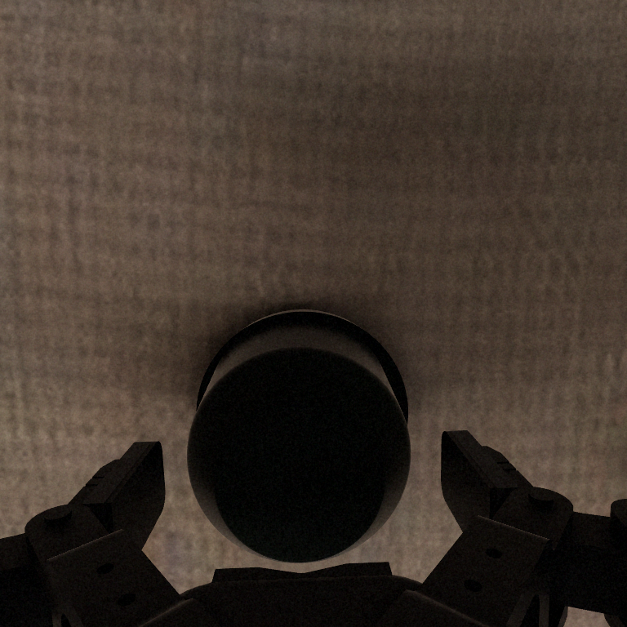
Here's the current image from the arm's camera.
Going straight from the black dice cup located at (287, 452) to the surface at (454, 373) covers ten centimetres.
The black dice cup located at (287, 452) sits thirteen centimetres from the camera.
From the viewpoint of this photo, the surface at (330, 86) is eighteen centimetres away.
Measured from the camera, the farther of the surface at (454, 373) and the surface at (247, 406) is the surface at (454, 373).
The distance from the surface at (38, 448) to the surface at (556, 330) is twenty-three centimetres.
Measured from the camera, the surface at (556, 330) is twenty centimetres away.
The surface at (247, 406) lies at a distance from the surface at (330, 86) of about thirteen centimetres.
